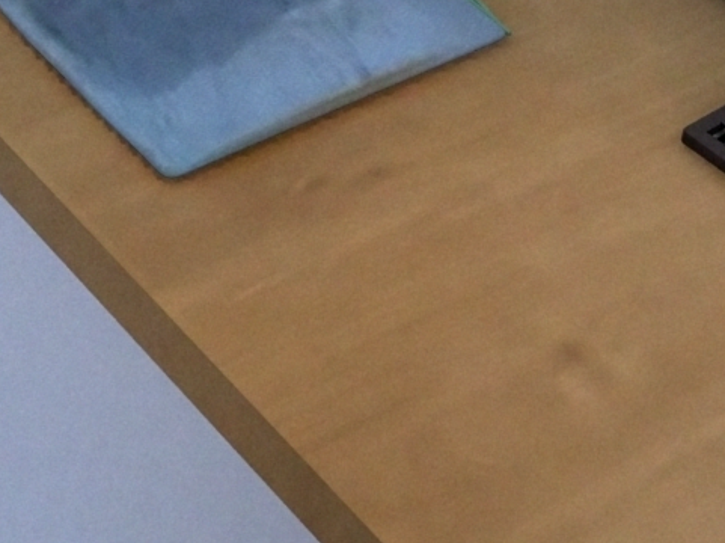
* **depth reading for the surface at (x=333, y=23):** 96.4 centimetres.
* **distance camera to the surface at (x=29, y=2):** 95.4 centimetres.
* **d(the surface at (x=333, y=23), the surface at (x=284, y=23)):** 2.2 centimetres.
* **depth reading for the surface at (x=284, y=23):** 96.0 centimetres.
* **the surface at (x=53, y=35) depth (from camera):** 93.9 centimetres.
